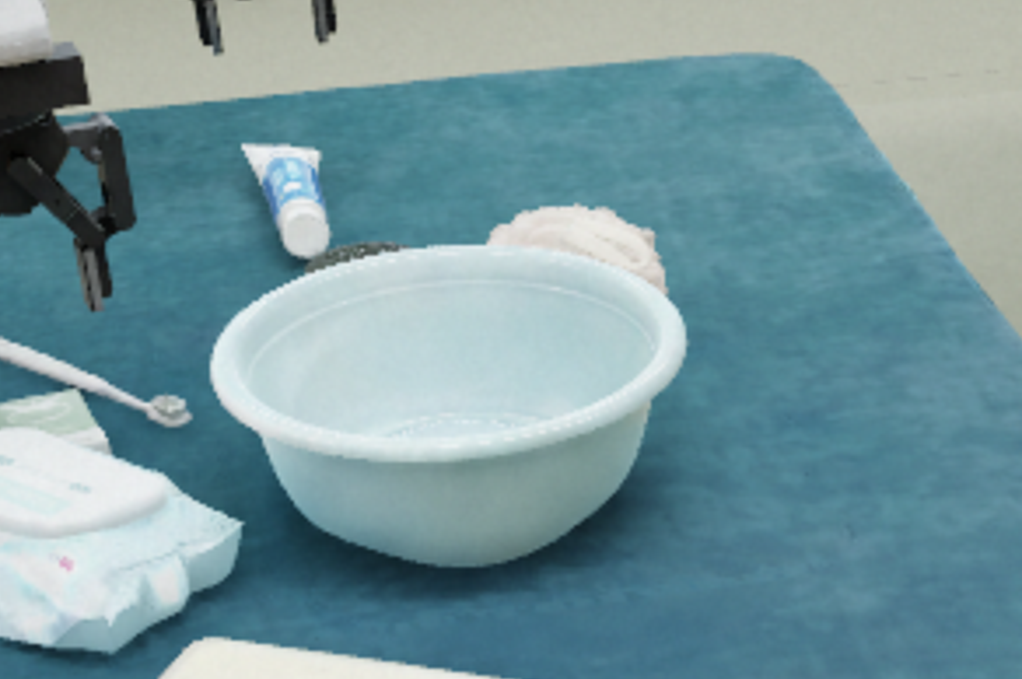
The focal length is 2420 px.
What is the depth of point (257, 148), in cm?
176.7
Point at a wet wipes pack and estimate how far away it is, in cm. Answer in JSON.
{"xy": [92, 526], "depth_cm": 123.3}
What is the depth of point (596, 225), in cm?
148.9
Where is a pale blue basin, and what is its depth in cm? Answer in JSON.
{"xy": [467, 421], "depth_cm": 143.6}
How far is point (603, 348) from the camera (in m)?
1.408
